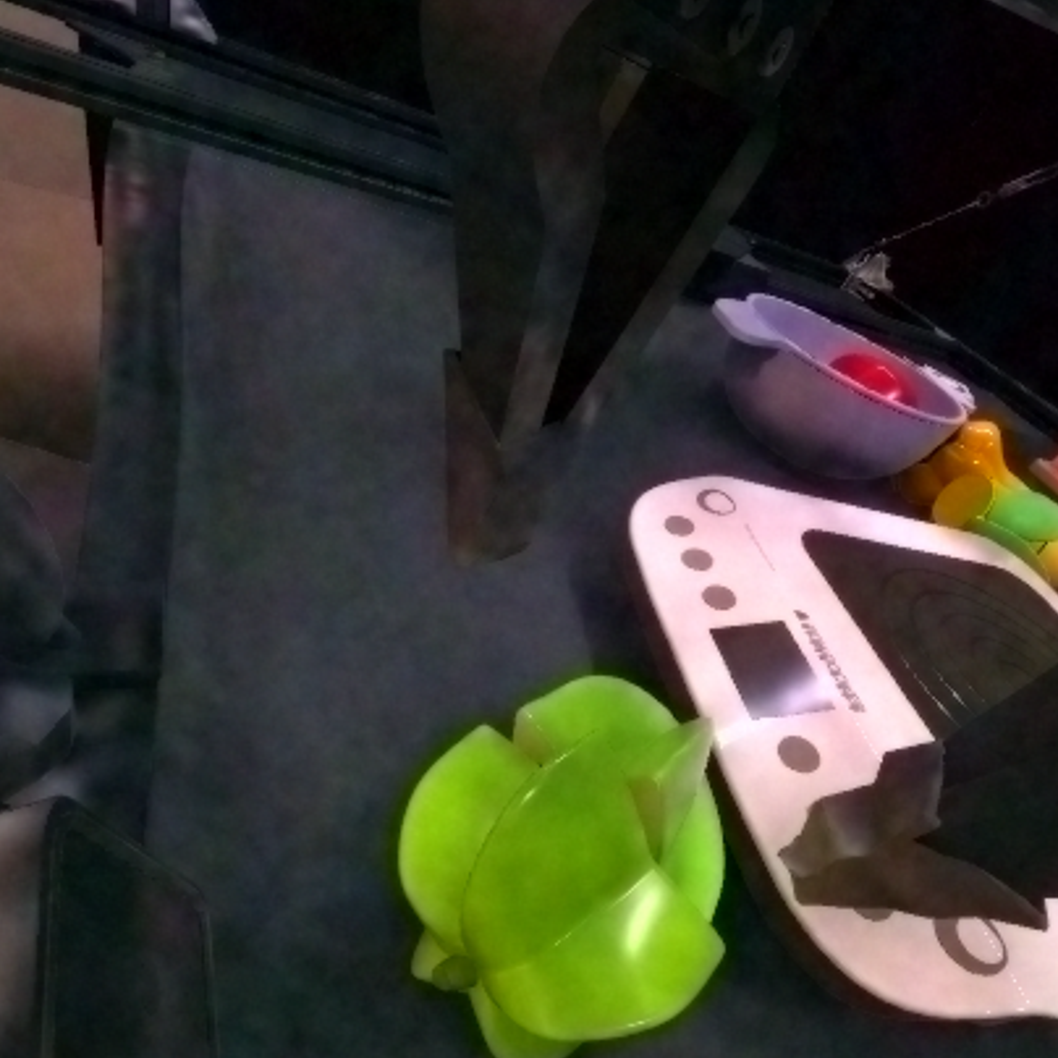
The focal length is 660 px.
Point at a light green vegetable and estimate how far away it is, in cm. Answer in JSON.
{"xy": [548, 896], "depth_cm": 8.8}
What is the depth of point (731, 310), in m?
0.306
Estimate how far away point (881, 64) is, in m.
0.625
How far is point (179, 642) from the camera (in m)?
0.140
